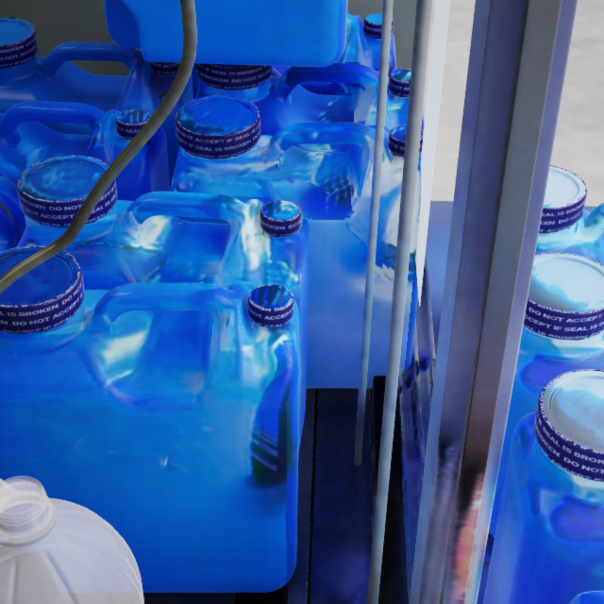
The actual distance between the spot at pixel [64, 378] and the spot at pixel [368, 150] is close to 1.8ft.
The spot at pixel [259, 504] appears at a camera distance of 4.0ft.
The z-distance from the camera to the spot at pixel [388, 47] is 3.8ft.
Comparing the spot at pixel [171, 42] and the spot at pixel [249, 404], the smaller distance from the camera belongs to the spot at pixel [249, 404].
